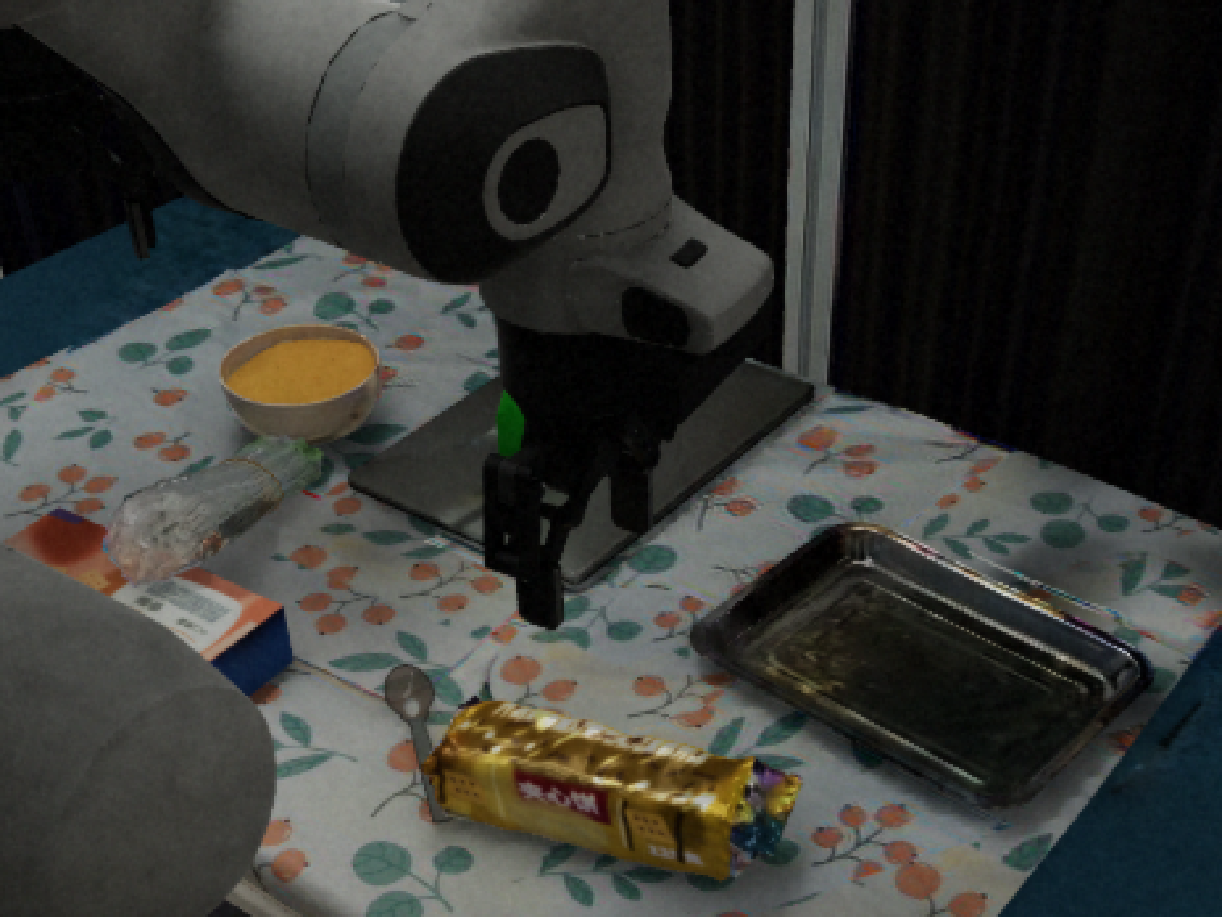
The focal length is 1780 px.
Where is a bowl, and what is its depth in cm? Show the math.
Position in the image: (296, 420)
Endpoints: (221, 384), (379, 384)
Size in the image = 379 - 221 = 158 px
Physical size: about 12.0 cm
Distance = focal length * physical size / size in the image = 1780 * 12.0 / 158 = 135.2 cm
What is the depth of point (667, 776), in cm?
98.8
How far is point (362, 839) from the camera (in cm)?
102.9
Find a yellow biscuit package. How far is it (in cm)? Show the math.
Position in the image: (743, 818)
Endpoints: (432, 750), (782, 829)
Size in the image = sqrt((782 - 432)^2 + (829 - 750)^2) = 359 px
Physical size: about 20.4 cm
Distance = focal length * physical size / size in the image = 1780 * 20.4 / 359 = 101.1 cm
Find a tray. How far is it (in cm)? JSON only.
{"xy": [928, 678], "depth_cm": 113.5}
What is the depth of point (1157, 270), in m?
1.397
